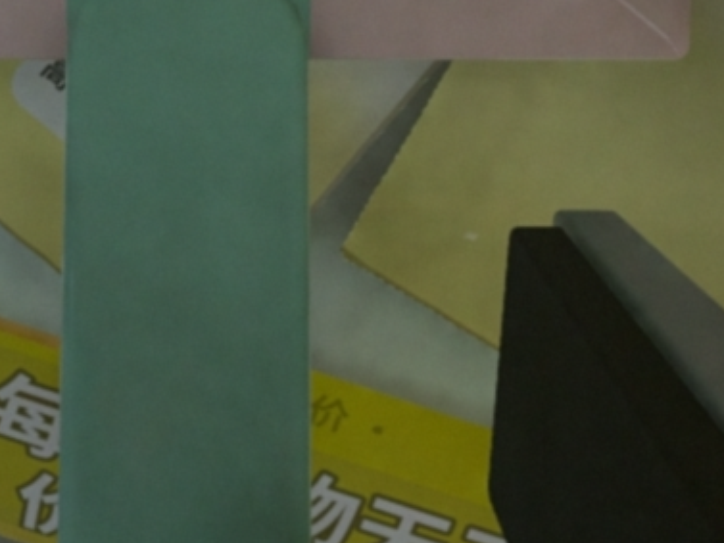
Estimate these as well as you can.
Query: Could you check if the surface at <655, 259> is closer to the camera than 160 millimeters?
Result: Yes.
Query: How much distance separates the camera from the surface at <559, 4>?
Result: ~122 millimeters.
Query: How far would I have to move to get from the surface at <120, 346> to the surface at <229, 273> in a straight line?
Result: ~11 millimeters.
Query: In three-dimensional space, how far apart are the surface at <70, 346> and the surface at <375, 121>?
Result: ~91 millimeters.
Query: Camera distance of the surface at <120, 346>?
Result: ~114 millimeters.
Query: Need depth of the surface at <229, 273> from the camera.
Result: ~115 millimeters.
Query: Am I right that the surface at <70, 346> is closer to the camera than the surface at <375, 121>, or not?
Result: Yes.
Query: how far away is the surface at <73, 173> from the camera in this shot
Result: ~115 millimeters.
